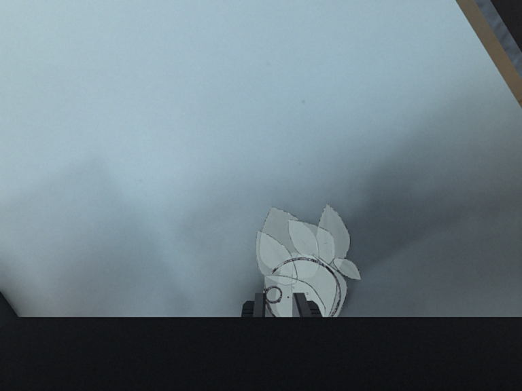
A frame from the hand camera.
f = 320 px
For a straight-on approach to the point at (219, 126), shift the end effector 0.038m to the left and 0.113m up.
Along the gripper's pointing direction, the thin hoop bangle at (284, 263) lies ahead of the fingertips by 0.018m.
To face the thin hoop bangle at (284, 263) head-on, the arm should shift in its camera frame up.
In this image, the point at (460, 12) sits on the gripper's right.
Measured along the approach axis, the fingertips are short of the point at (200, 17) by 0.021m.
To center the point at (200, 17) on the tool axis, the gripper moves 0.047m to the left and 0.176m up.
The fingertips would draw even with the point at (460, 12) after a forward move of 0.018m.
